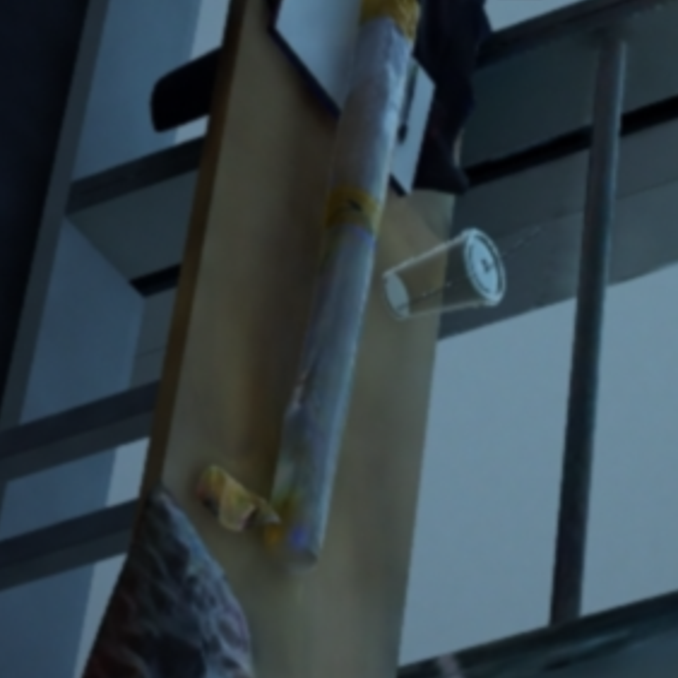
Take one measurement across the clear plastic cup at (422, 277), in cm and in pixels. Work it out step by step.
Actual size: about 7.1 cm
Edges: (416, 257), (435, 314)
Size in the image = sqrt((435 - 416)^2 + (314 - 257)^2) = 60 px
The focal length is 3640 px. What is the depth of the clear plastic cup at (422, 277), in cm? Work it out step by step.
Distance from the camera = focal length * actual size / size in the image = 3640 * 7.1 / 60 = 430.7 cm
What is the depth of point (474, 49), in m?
4.70
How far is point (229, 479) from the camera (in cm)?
388.8
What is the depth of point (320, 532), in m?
3.95
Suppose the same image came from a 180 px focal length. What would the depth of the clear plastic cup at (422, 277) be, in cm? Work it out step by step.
Distance from the camera = focal length * actual size / size in the image = 180 * 7.1 / 60 = 21.3 cm
